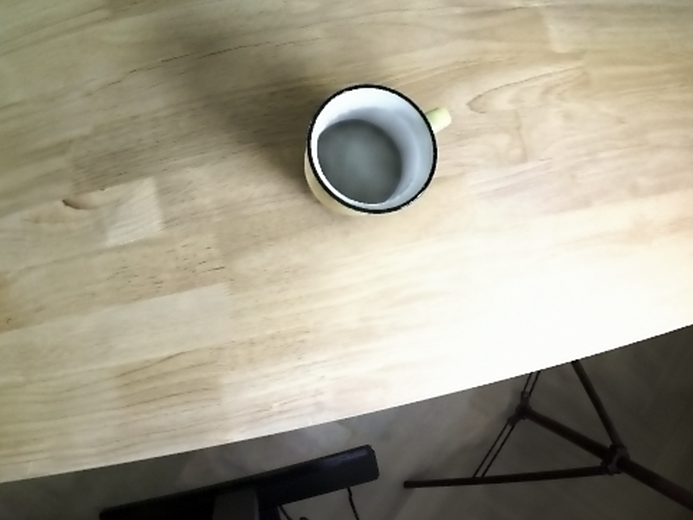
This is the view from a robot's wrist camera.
Can you estimate how far the point at (644, 218) is from the point at (439, 95)? Report lengths in millimetres. Digits only.
245
Camera-to-point at (50, 37) range? Report lengths in millimetres. Digits only.
468
Depth of the point at (644, 218) from the viewer? Report lengths in millimetres. Digits only.
561
depth of the point at (155, 92)
Report lengths in millimetres. Digits only.
483
